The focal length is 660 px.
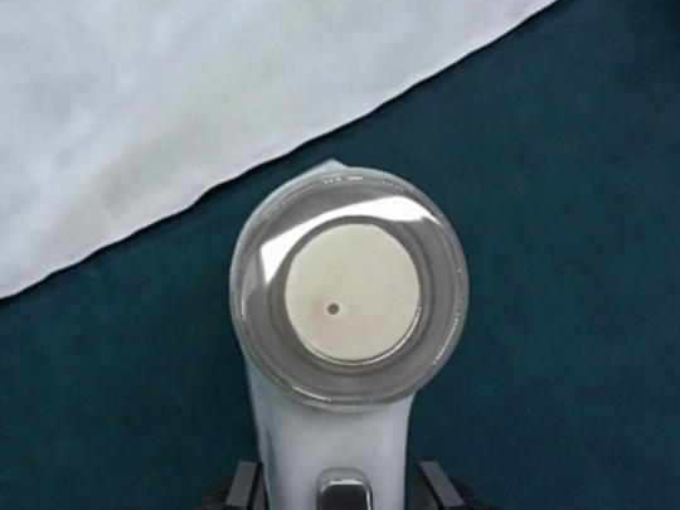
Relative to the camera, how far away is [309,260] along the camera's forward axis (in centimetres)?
14.0

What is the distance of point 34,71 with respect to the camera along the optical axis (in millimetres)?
280

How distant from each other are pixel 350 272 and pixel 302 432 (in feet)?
0.155

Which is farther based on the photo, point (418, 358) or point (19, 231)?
point (19, 231)

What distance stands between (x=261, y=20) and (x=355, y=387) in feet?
0.622

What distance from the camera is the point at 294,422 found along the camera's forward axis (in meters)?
0.164

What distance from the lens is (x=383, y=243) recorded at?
0.141m

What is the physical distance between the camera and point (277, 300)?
149mm

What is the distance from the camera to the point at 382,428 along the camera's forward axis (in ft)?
0.539

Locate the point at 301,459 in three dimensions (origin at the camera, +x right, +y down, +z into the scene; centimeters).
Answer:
(-0.9, 5.0, 16.4)

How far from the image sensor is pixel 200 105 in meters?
0.278

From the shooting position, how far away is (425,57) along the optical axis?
288 millimetres

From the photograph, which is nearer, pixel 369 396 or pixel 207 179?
pixel 369 396

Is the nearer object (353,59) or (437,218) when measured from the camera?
(437,218)

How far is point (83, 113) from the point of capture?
28.0 centimetres

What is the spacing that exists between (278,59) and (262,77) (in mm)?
10

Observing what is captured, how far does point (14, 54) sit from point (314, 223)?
205 millimetres

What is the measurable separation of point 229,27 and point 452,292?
18.6 cm

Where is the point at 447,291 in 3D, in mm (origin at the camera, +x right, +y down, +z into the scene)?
(24, 8, 151)

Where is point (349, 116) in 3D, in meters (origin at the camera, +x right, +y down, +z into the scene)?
(0.004, -0.060, 0.286)

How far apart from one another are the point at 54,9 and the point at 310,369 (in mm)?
223
